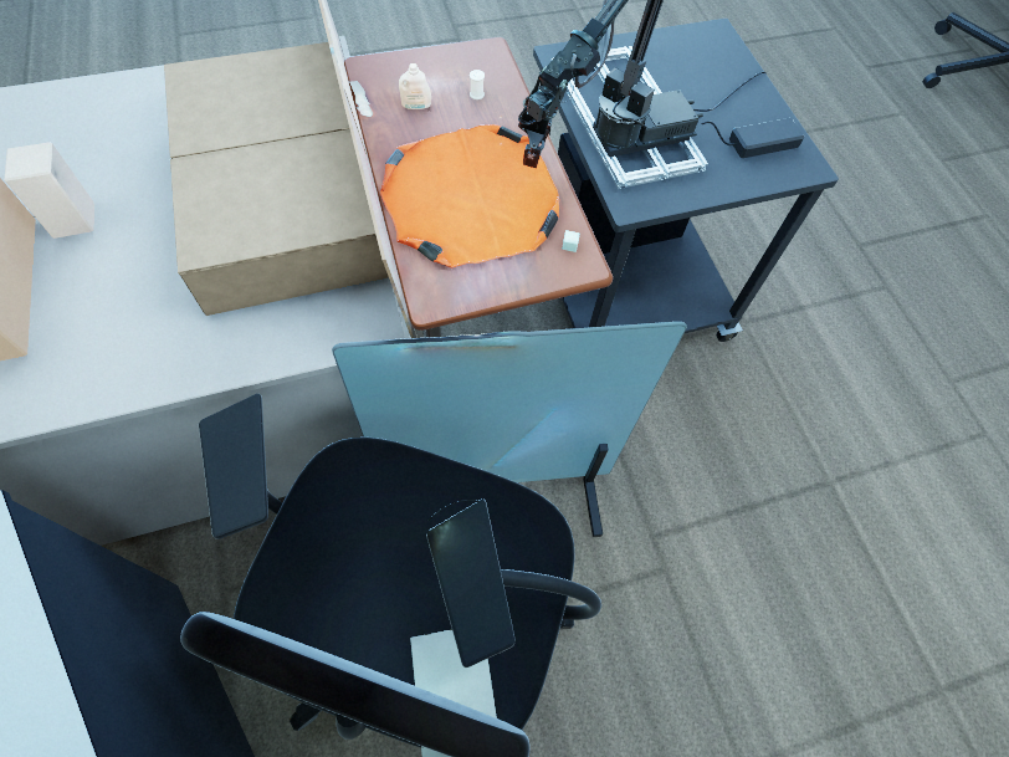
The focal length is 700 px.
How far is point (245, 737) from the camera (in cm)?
140.2
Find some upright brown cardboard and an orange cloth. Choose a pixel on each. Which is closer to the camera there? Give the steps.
Upright brown cardboard: pixel (367, 184), depth ≈ 103.7 cm
Orange cloth: pixel (485, 178), depth ≈ 127.0 cm
Compare the depths: 103.7 < 127.0
Answer: upright brown cardboard
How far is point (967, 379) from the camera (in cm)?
200.0
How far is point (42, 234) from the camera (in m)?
1.285
